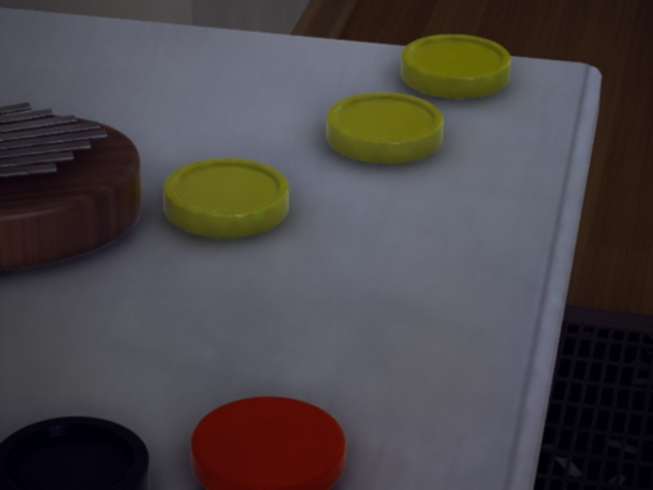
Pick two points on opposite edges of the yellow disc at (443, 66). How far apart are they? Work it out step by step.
Real size ≈ 3.1 cm
Edges: (401, 66), (509, 66)
Apparent size = 509 − 401 = 108 px
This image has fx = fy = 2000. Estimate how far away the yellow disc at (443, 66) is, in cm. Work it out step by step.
Distance from the camera = focal length × real size ÷ apparent size = 2000 × 3.1 ÷ 108 = 57.4 cm
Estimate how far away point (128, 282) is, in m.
0.480
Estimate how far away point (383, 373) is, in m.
0.447
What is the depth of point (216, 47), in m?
0.603
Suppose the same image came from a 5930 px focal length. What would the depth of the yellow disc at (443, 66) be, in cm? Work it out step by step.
Distance from the camera = focal length × real size ÷ apparent size = 5930 × 3.1 ÷ 108 = 170.2 cm
